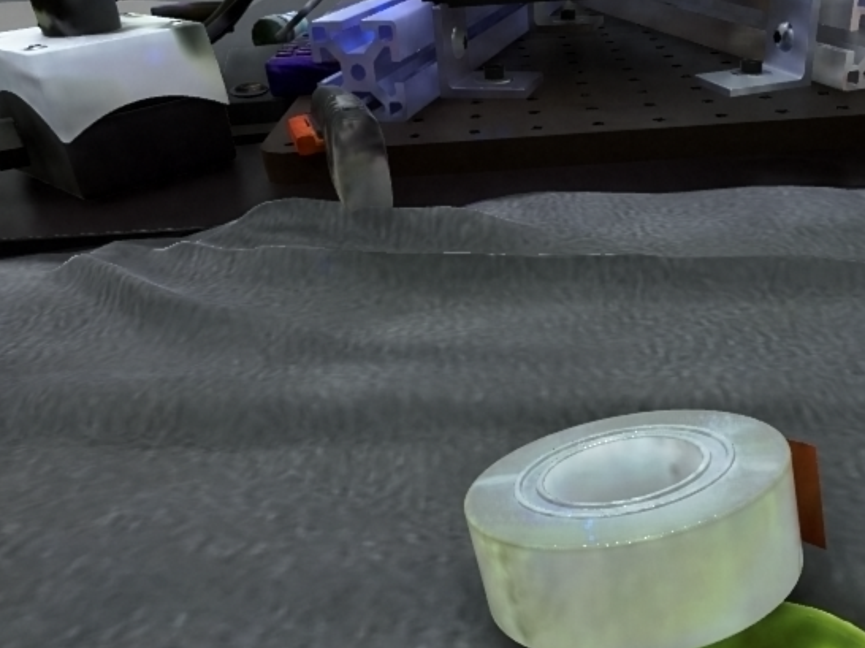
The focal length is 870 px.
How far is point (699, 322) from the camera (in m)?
0.240
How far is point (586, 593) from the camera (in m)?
0.121
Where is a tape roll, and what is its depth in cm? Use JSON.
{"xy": [637, 531], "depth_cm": 11.9}
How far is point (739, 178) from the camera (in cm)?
33.2
